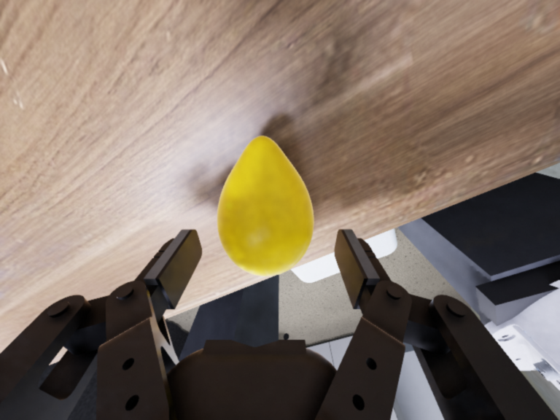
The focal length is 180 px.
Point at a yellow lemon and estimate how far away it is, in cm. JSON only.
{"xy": [283, 233], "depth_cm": 8.7}
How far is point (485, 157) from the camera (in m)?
0.12
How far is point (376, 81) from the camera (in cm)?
10.2
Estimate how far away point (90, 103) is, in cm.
10.9
